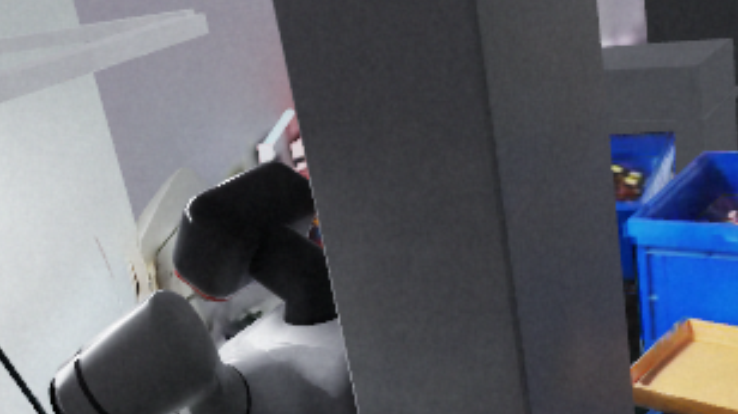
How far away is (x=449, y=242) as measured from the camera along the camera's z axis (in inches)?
26.96

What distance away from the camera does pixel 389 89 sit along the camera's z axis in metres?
0.666

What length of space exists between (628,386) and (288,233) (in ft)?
1.125

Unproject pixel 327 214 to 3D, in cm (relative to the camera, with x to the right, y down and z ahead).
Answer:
(-3.1, 0.6, 73.2)

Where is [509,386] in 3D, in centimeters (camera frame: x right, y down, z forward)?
(10.1, 12.9, 70.2)

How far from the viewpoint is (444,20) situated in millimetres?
628

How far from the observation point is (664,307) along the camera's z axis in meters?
1.680

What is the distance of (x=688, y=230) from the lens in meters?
1.596

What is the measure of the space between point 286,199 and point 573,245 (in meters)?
0.291

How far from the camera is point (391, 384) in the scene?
75.9 cm

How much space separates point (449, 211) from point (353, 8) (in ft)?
0.491

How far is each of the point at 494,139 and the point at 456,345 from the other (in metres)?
0.161

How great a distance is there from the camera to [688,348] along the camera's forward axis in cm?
155.4

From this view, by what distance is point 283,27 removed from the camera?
0.693 meters
